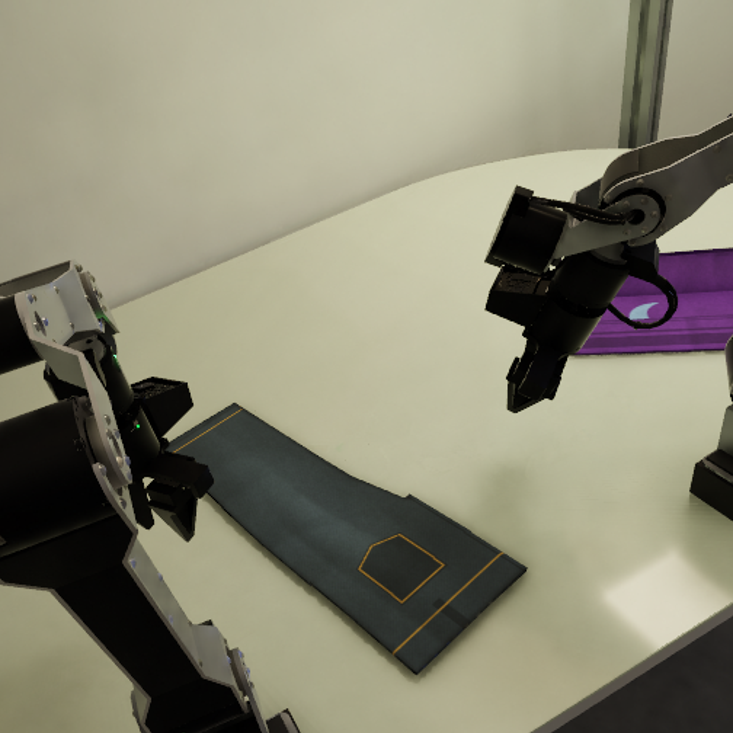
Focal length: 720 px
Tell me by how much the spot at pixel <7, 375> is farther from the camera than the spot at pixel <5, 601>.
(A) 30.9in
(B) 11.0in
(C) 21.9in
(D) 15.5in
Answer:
(D) 15.5in
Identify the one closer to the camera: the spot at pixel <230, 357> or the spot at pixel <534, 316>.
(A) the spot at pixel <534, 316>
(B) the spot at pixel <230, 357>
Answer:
(A) the spot at pixel <534, 316>
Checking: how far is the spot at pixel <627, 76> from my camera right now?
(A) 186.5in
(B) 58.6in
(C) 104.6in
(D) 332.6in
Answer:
(B) 58.6in
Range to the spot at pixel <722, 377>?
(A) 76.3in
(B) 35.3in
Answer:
(B) 35.3in
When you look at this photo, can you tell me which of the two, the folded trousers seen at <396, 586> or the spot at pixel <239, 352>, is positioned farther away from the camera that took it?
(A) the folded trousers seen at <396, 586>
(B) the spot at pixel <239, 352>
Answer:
(B) the spot at pixel <239, 352>
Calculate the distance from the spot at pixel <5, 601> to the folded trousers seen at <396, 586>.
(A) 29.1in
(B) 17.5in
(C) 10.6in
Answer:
(B) 17.5in
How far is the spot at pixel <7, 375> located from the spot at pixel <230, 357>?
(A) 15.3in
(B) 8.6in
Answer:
(A) 15.3in
